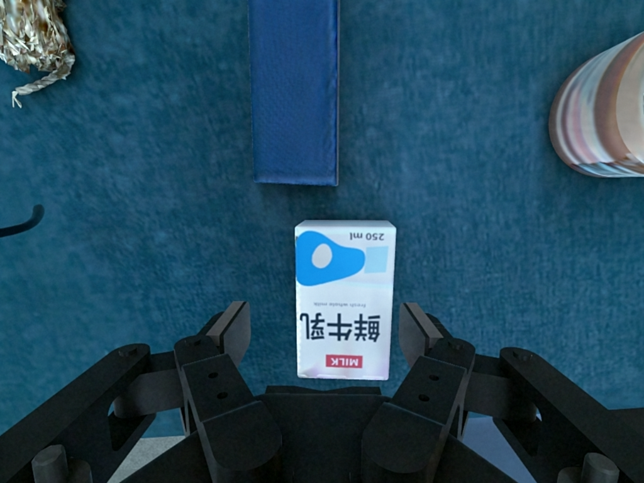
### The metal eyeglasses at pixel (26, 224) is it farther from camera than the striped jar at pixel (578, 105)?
no

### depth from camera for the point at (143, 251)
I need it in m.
0.255 meters

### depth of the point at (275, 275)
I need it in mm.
248 millimeters

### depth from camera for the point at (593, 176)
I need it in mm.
215 millimeters

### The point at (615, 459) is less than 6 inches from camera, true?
yes

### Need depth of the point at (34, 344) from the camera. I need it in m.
0.279 meters

